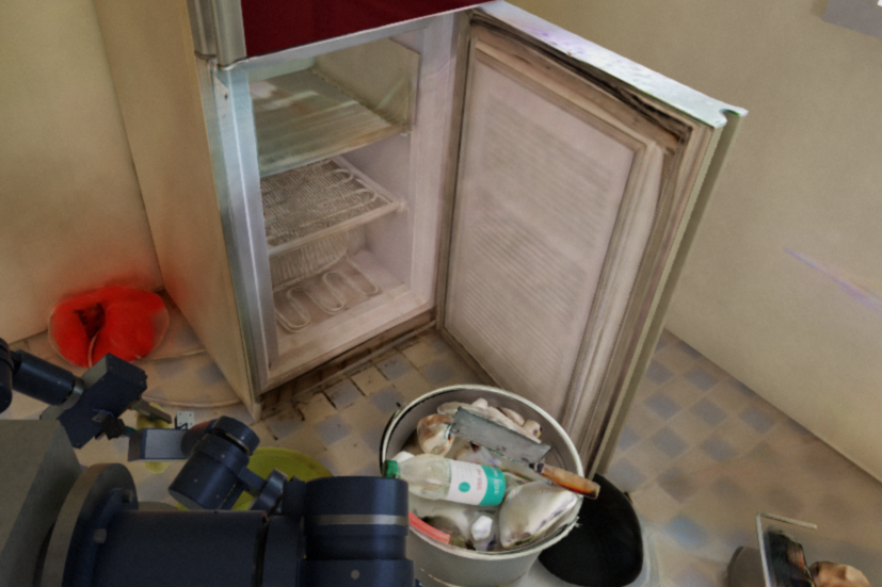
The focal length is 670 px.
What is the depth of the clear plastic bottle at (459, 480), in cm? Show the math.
True size ≈ 17.4 cm
Opposite edges: (396, 470), (504, 488)
Size in the image = √((504 - 396)² + (488 - 470)²) = 109 px
Distance from the camera = focal length · true size / size in the image = 670 · 17.4 / 109 = 107.0 cm
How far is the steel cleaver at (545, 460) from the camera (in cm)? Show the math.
True size ≈ 26.3 cm
Opposite edges: (454, 417), (600, 487)
Size in the image = √((600 - 454)² + (487 - 417)²) = 162 px
Distance from the camera = focal length · true size / size in the image = 670 · 26.3 / 162 = 108.8 cm
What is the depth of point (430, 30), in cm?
124.4
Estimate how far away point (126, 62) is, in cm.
131.8
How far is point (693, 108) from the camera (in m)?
0.874
